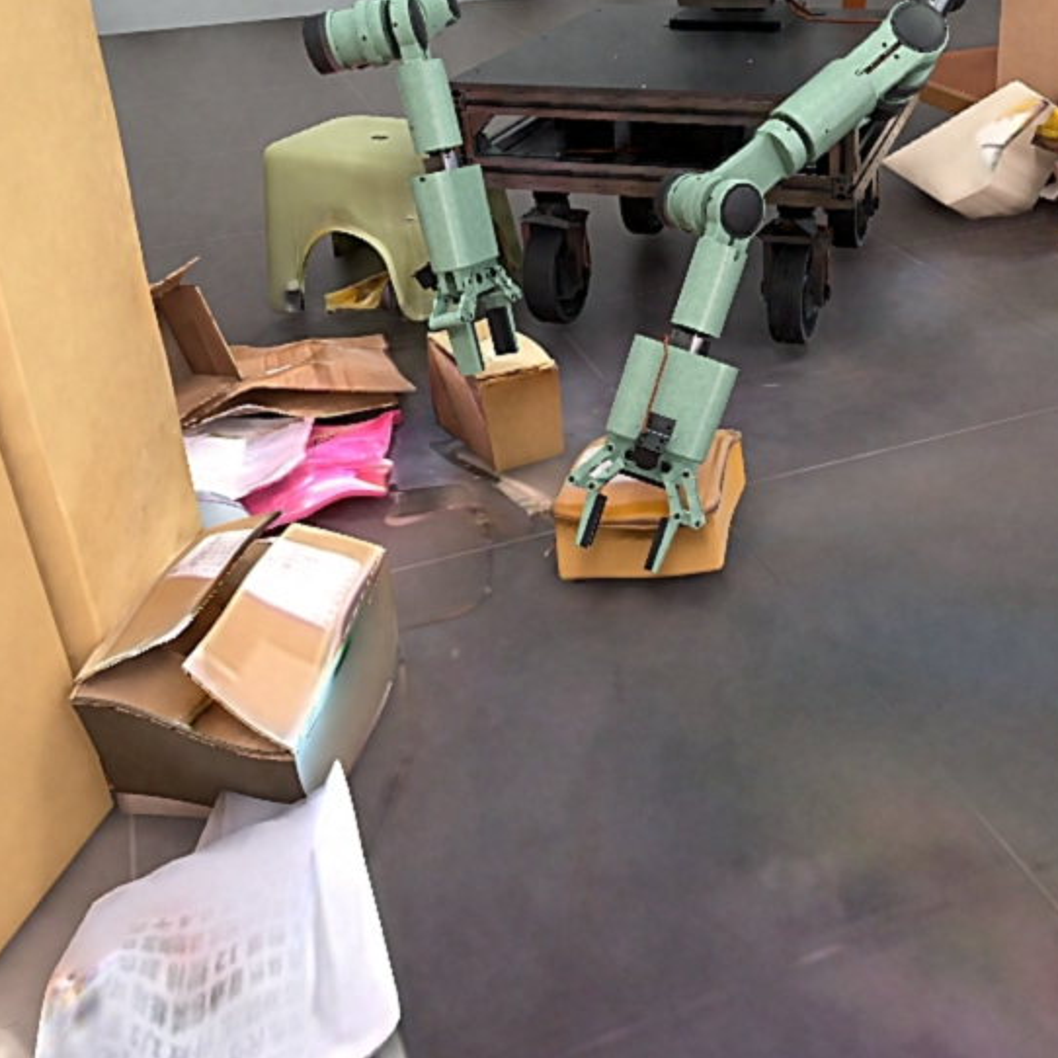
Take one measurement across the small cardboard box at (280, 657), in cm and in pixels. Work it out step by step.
Real size ≈ 26.1 cm
Edge pixels: (74, 690), (397, 639)
Size in the image = √((397 − 74)² + (690 − 639)²) = 327 px
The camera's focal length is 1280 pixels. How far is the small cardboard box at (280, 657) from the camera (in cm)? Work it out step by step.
Depth = focal length × real size ÷ size in the image = 1280 × 26.1 ÷ 327 = 102.2 cm
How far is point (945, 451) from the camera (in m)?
1.479
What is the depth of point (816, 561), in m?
1.285
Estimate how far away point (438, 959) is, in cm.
86.7
